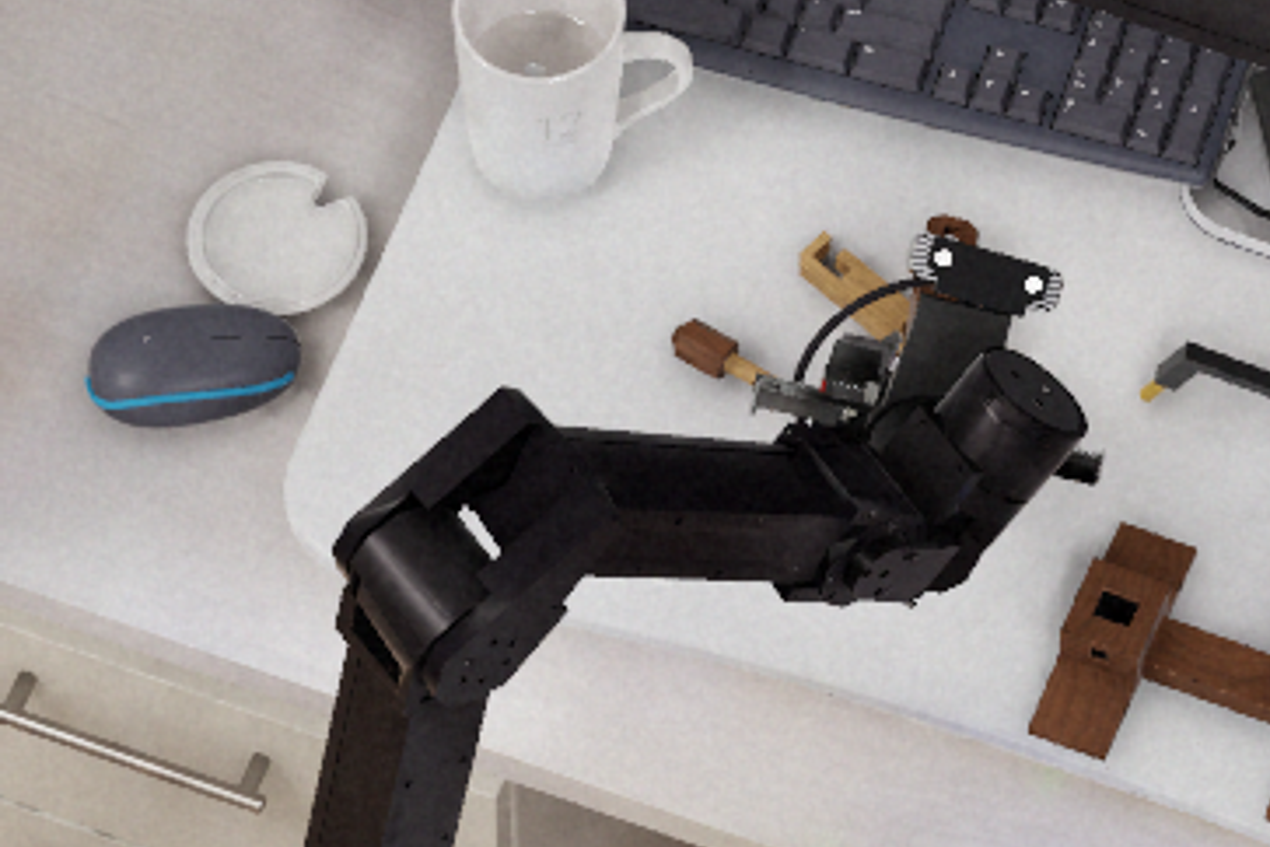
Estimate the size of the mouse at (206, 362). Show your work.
Real span ≈ 10.7 cm
Opposite edges: (84, 378), (300, 351)
Span in pixels = √((300 − 84)² + (378 − 351)²) = 218 px
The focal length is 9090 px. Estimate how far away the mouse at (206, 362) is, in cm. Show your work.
Depth = focal length × real span ÷ span in pixels = 9090 × 10.7 ÷ 218 = 446.2 cm
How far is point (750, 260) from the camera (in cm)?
449.8
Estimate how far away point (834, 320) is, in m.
4.34
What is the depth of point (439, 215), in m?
4.50
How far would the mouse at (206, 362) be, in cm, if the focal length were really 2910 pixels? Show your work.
Depth = focal length × real span ÷ span in pixels = 2910 × 10.7 ÷ 218 = 142.8 cm
